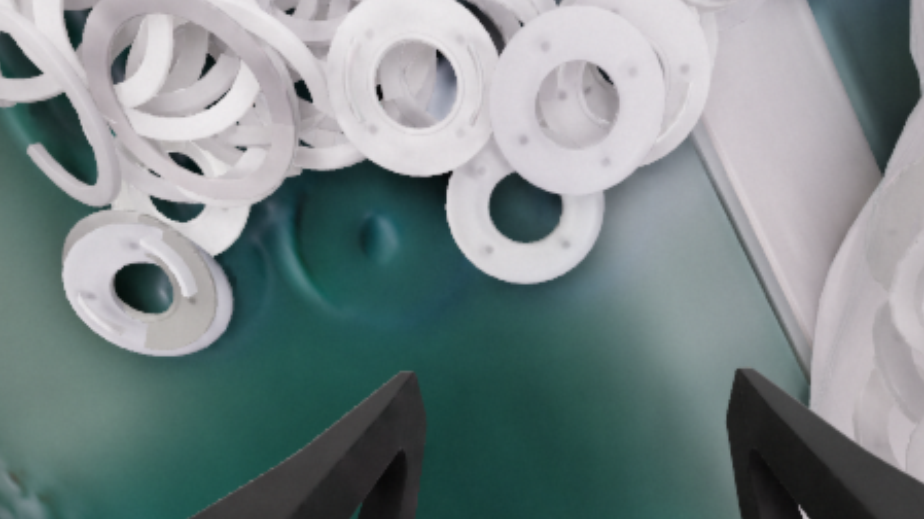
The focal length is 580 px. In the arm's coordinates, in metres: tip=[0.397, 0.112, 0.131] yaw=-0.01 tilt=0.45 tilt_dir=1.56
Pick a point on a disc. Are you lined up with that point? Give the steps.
Disc: pixel (571, 241)
Spot straight below the gripper: (573, 320)
Gap right in the image ~ 0.000 m
Gap up in the image ~ 0.026 m
Image right, in the arm's axes = (cos(yaw), sin(yaw)) = (cos(-0.01), sin(-0.01)) = (1.000, -0.010)
Image up, in the arm's axes = (-sin(yaw), cos(yaw)) = (0.010, 1.000)
Move = gap right * image right + gap up * image up = 0.000 * (1.000, -0.010) + 0.026 * (0.010, 1.000) = (0.000, 0.026) m
New position = tip + move = (0.397, 0.112) + (0.000, 0.026) = (0.397, 0.138) m
Length of the move = sqrt(0.000**2 + 0.026**2) = 0.026 m
Lined up (within 0.02 m)? 0.026 >= 0.02, so no
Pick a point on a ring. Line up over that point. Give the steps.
Ring: pixel (208, 19)
Spot straight below the gripper: (573, 320)
Gap right in the image ~ -0.081 m
Gap up in the image ~ 0.079 m
Image right, in the arm's axes = (cos(yaw), sin(yaw)) = (cos(-0.01), sin(-0.01)) = (1.000, -0.010)
Image up, in the arm's axes = (-sin(yaw), cos(yaw)) = (0.010, 1.000)
Move = gap right * image right + gap up * image up = -0.081 * (1.000, -0.010) + 0.079 * (0.010, 1.000) = (-0.080, 0.080) m
New position = tip + move = (0.397, 0.112) + (-0.080, 0.080) = (0.317, 0.192) m
Length of the move = sqrt((-0.080)**2 + 0.080**2) = 0.113 m
Already lined up (within 0.02 m)? 0.113 >= 0.02, so no
